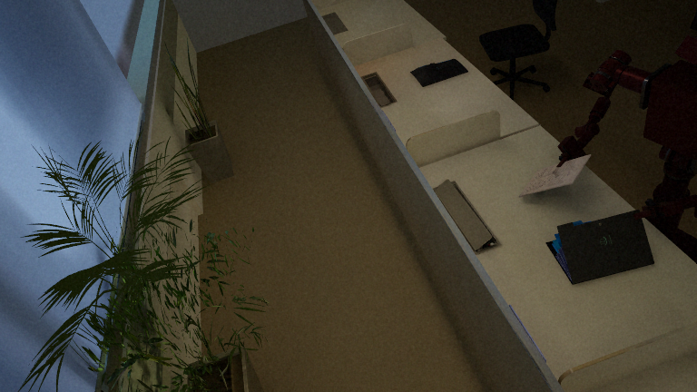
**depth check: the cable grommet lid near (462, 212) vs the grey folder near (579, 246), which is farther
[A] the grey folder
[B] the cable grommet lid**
[B]

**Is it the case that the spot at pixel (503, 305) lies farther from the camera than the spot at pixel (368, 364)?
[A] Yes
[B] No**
[B]

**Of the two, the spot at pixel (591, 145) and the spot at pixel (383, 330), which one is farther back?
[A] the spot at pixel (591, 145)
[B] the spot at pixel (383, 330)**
[A]

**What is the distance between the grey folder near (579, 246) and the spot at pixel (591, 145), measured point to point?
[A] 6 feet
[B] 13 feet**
[A]

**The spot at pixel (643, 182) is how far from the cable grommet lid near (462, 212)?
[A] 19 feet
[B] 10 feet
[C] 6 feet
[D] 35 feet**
[C]

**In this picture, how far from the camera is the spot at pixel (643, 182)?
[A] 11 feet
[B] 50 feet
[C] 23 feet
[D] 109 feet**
[A]

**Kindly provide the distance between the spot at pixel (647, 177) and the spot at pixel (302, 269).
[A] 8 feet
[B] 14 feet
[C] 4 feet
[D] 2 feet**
[A]

